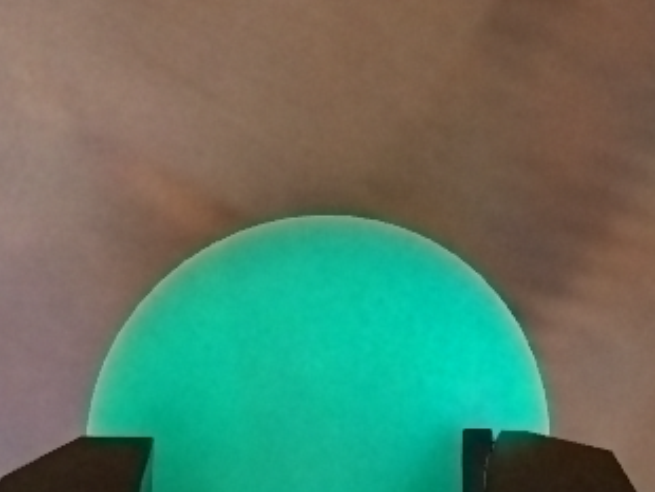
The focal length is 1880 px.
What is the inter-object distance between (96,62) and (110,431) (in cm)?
4.5

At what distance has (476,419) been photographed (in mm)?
154

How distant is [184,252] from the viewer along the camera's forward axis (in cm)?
19.8

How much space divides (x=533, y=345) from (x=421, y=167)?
0.95 inches

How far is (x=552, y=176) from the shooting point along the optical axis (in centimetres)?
19.3

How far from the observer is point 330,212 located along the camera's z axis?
19.6cm

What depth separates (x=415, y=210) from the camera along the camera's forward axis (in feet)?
0.641

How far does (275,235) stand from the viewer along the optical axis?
162 mm

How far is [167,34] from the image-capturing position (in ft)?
0.615

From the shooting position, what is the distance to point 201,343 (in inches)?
6.09

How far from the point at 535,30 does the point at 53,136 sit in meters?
0.050

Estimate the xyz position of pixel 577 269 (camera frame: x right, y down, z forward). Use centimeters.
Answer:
(2.6, 0.2, 19.8)

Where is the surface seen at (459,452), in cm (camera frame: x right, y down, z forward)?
(1.1, 1.7, 15.2)

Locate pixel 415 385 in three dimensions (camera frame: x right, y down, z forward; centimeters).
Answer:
(0.7, 1.1, 15.1)

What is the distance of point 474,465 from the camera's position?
0.466 feet
